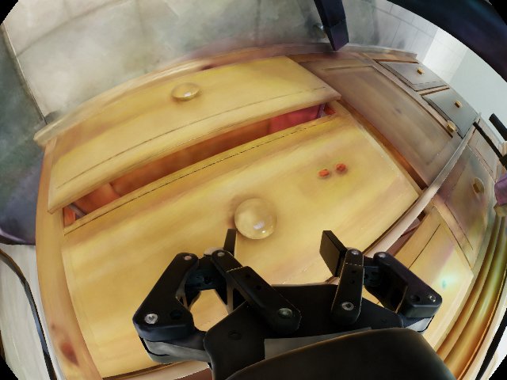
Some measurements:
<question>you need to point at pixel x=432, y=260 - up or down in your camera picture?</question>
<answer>Down</answer>
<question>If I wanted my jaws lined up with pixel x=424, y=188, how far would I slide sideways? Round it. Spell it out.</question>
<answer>Right: thirty centimetres</answer>
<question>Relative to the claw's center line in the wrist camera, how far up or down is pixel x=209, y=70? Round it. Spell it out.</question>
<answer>Up: twenty-three centimetres</answer>
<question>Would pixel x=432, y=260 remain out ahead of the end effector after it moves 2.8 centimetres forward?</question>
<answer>No</answer>
